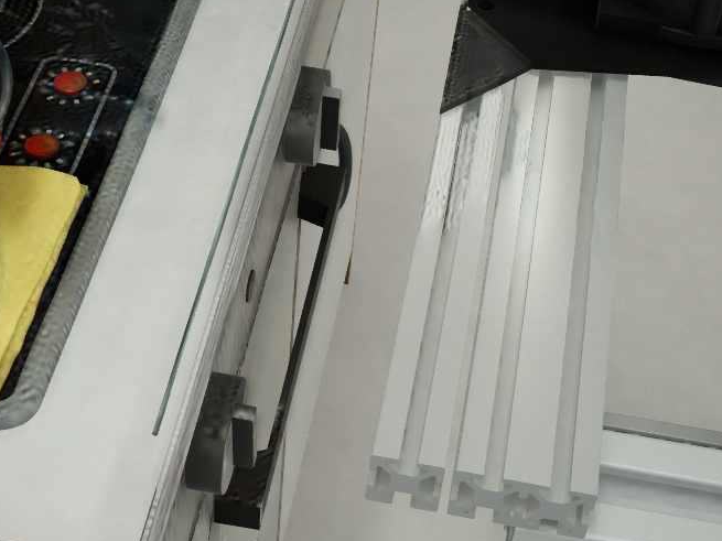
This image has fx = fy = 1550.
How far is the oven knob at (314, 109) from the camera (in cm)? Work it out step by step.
Physical size: about 4.1 cm
Edges: (307, 165), (321, 68)
Apparent size = sqrt((321 - 307)^2 + (165 - 68)^2) = 98 px
Depth = focal length * physical size / apparent size = 1550 * 4.1 / 98 = 64.8 cm
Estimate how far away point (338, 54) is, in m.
0.836
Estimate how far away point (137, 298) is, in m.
0.509
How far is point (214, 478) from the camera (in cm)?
52.9
